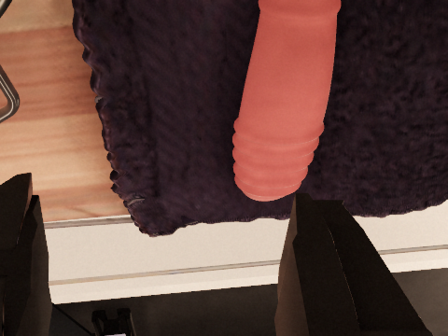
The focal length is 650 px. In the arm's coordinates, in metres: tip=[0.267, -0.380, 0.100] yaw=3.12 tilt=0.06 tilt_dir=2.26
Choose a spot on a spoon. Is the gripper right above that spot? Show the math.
Spoon: pixel (273, 77)
Going straight down, the gripper lands at: (152, 64)
Offset right in the image ≈ 0.029 m
Offset up in the image ≈ 0.003 m
Image right, in the arm's axes = (cos(yaw), sin(yaw)) = (cos(3.12), sin(3.12)) = (-1.000, 0.022)
Image up, in the arm's axes = (-sin(yaw), cos(yaw)) = (-0.022, -1.000)
Move = offset right × image right + offset up × image up = 0.029 × (-1.000, 0.022) + 0.003 × (-0.022, -1.000) = (-0.029, -0.002) m
New position = tip + move = (0.267, -0.380) + (-0.029, -0.002) = (0.238, -0.382) m
Length of the move = √((-0.029)² + (-0.002)²) = 0.029 m
Lined up (within 0.02 m)? 0.029 ≥ 0.02, so no
